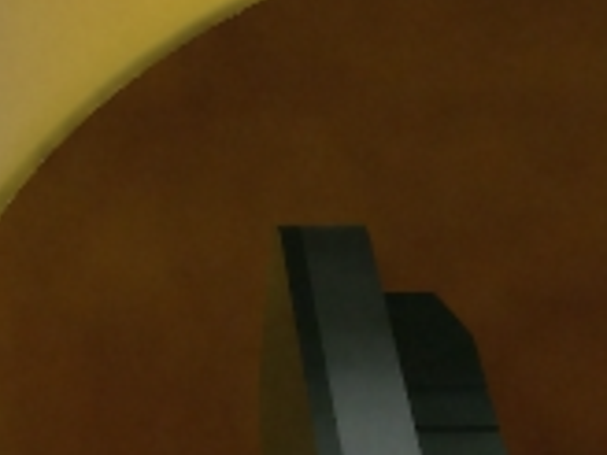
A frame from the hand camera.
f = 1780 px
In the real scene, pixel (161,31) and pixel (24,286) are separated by 69 millimeters, point to point.
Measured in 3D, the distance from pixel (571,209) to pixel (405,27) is 31 millimeters.
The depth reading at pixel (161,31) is 105 millimeters.
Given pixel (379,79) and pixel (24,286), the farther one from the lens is pixel (379,79).
